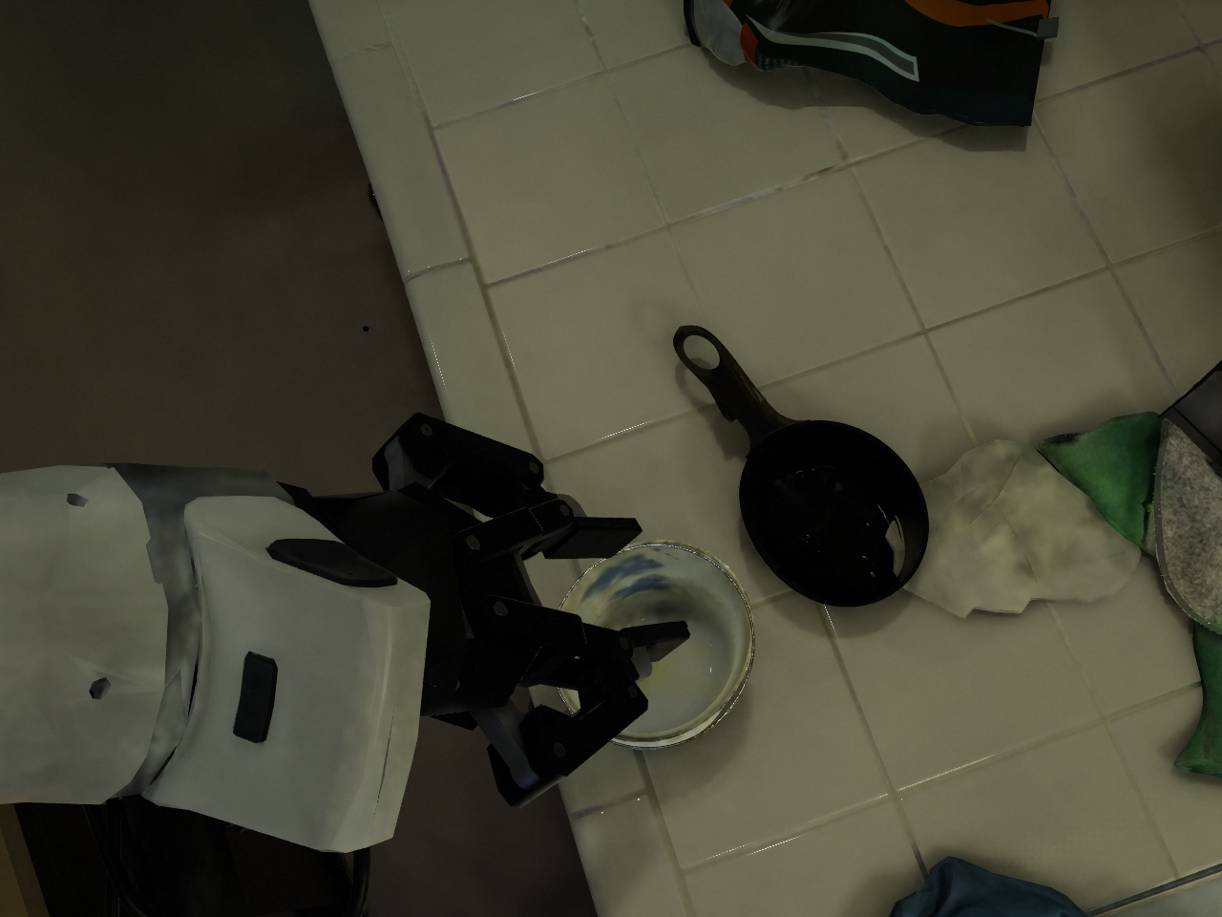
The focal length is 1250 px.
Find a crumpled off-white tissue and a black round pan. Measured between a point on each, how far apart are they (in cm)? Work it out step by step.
Crumpled off-white tissue: at (976, 531), depth: about 63.1 cm
Black round pan: at (838, 498), depth: about 65.7 cm
Difference in the image plane: about 6.7 cm
Depth difference = 65.7 - 63.1 = 2.6 cm
Distance = sqrt(difference in the image plane^2 + depth difference^2) = sqrt(6.7^2 + 2.6^2) = 7.2 cm
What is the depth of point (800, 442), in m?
0.640
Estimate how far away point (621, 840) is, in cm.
61.1
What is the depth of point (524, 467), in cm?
46.0
